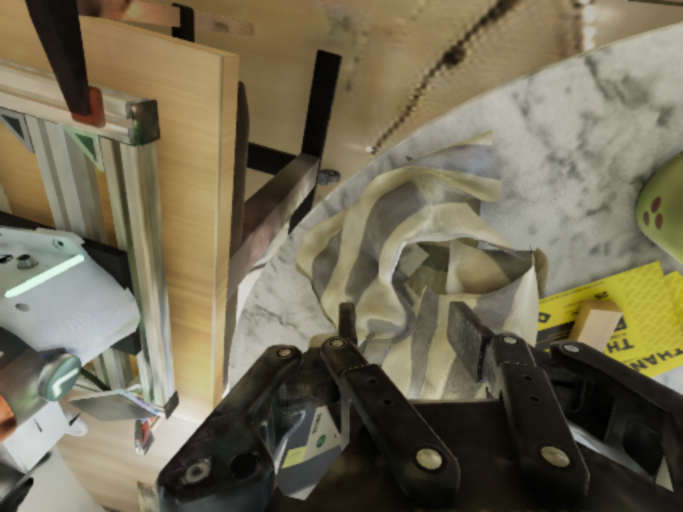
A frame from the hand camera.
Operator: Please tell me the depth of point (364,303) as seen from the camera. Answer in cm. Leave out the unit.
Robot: 23.7
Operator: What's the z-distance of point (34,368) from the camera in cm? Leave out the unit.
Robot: 31.0
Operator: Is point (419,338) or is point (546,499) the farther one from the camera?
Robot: point (419,338)
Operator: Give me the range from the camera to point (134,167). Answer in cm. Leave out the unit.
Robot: 32.1
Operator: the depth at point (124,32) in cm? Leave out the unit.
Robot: 29.4
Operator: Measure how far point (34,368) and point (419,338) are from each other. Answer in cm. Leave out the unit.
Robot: 35.4
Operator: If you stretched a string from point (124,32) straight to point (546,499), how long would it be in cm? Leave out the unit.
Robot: 40.7
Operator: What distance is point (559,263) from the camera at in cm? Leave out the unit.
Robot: 29.2
